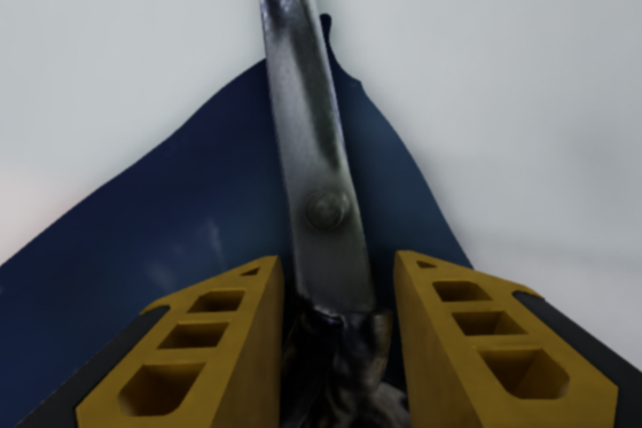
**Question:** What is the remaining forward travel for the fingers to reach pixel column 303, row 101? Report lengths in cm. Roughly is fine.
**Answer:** Roughly 3 centimeters

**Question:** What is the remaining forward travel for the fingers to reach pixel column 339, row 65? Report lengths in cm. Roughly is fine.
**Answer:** Roughly 6 centimeters

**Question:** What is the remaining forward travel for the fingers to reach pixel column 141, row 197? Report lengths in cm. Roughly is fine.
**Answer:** Roughly 2 centimeters

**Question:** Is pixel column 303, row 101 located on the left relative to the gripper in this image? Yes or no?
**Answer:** Yes

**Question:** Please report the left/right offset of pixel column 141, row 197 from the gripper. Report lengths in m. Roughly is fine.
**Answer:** 0.07 meters to the left

